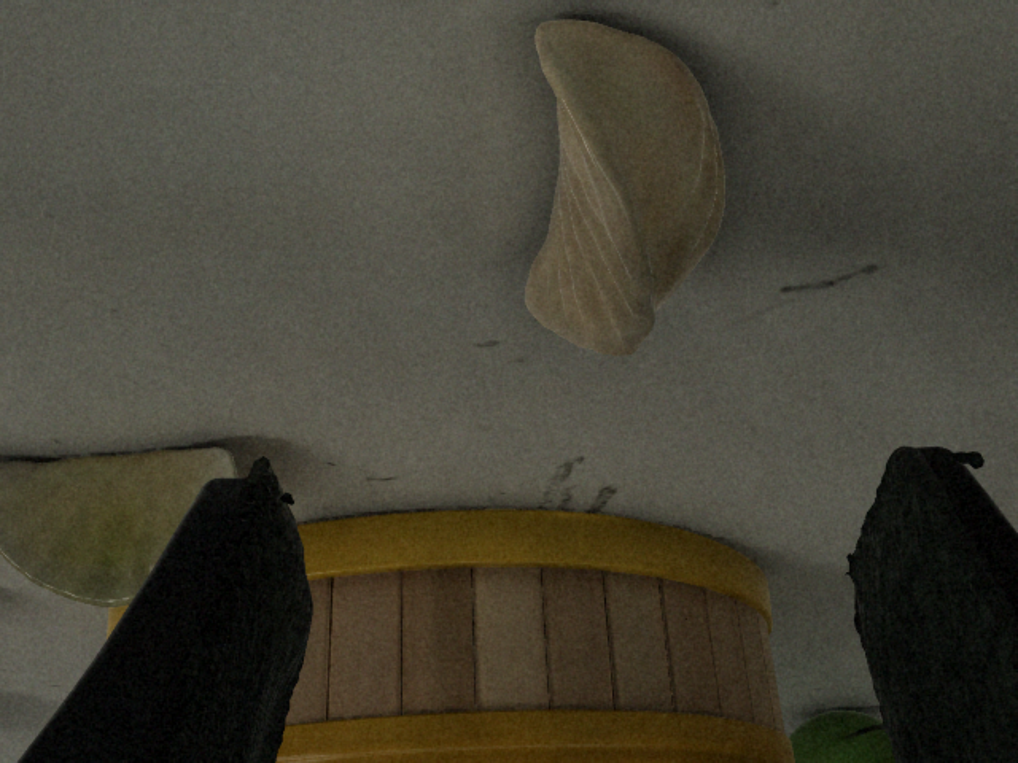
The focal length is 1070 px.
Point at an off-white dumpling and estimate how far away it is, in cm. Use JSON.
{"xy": [613, 253], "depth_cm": 13.4}
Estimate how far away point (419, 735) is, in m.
0.252
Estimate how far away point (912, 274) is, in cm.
18.8
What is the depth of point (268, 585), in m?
0.090
